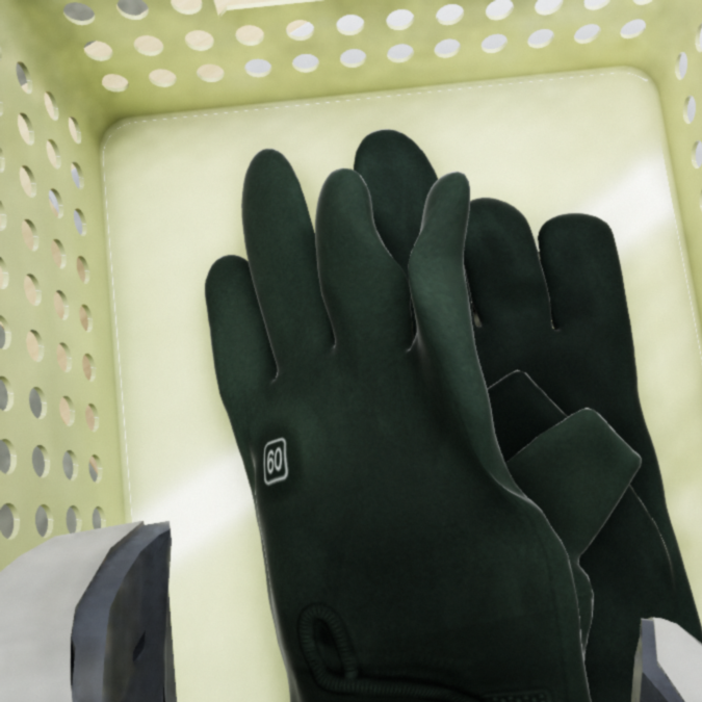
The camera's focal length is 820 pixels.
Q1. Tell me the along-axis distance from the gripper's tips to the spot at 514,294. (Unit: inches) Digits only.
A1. 5.8

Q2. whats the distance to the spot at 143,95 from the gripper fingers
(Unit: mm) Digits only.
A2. 207

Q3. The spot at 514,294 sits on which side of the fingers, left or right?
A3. right

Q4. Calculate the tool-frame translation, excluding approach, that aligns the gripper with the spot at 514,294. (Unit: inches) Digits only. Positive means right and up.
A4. [1.3, 0.8]

